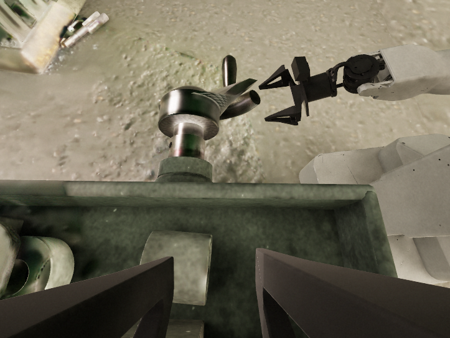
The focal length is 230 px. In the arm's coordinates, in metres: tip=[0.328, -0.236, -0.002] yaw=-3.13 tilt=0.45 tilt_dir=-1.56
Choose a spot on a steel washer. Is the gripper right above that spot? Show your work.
Steel washer: pixel (4, 244)
Spot straight below the gripper: (217, 261)
Gap right in the image ≈ -0.110 m
Gap up in the image ≈ 0.009 m
Image right, in the arm's axes = (cos(yaw), sin(yaw)) = (cos(-3.13), sin(-3.13)) = (-1.000, -0.012)
Image up, in the arm's axes = (-sin(yaw), cos(yaw)) = (0.012, -1.000)
Move = gap right × image right + gap up × image up = -0.110 × (-1.000, -0.012) + 0.009 × (0.012, -1.000) = (0.110, -0.008) m
Target = tip + move = (0.328, -0.236) + (0.110, -0.008) = (0.438, -0.244) m
Length of the move = √(0.110² + (-0.008)²) = 0.110 m
Lined up (within 0.02 m)? 0.110 ≥ 0.02, so no
